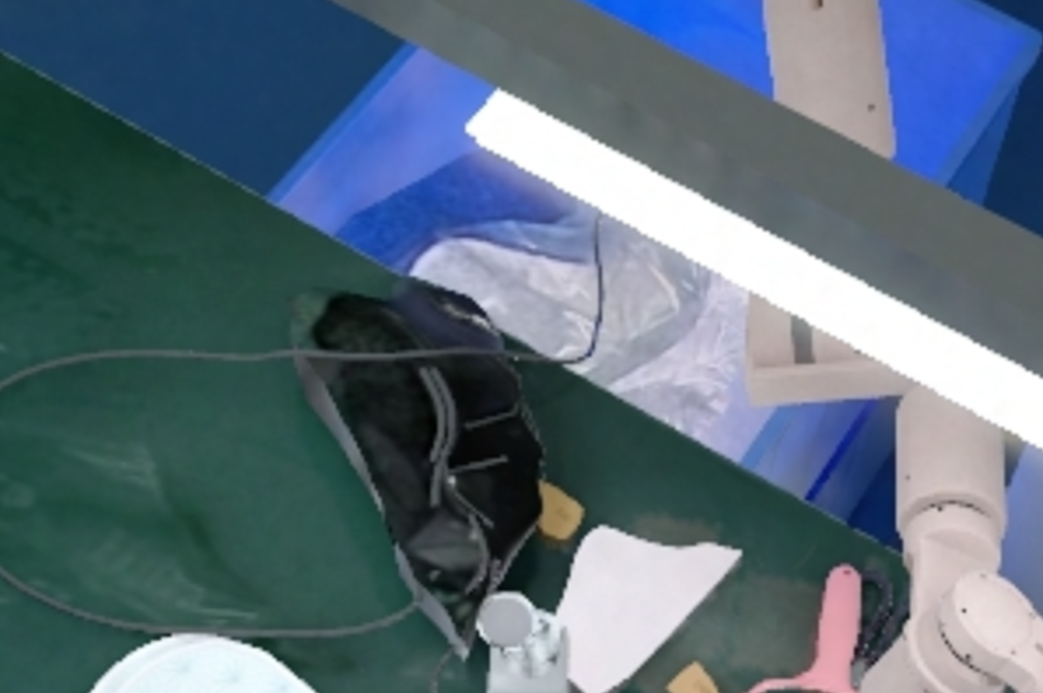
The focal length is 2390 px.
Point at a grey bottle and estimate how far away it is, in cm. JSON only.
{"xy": [526, 677], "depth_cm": 163.8}
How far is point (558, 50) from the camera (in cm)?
110.4
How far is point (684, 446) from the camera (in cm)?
189.5
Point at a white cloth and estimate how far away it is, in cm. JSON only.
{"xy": [645, 593], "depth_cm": 180.5}
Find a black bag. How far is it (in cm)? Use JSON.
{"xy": [463, 439], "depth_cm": 179.9}
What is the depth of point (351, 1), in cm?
115.0
